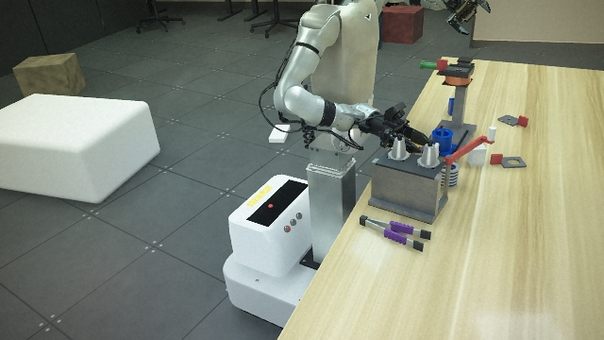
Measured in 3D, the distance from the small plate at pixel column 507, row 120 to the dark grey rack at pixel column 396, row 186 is 1.7 ft.
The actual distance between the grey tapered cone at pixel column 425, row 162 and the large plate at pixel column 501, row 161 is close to 0.9 ft.
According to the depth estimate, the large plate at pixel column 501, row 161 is 3.4 ft from the camera.
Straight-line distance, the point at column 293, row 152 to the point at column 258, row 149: 0.7 ft.
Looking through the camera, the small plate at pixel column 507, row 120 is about 4.0 ft away.
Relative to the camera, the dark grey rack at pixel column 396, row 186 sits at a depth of 3.0 ft.
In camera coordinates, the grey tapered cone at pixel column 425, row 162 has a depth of 2.9 ft.
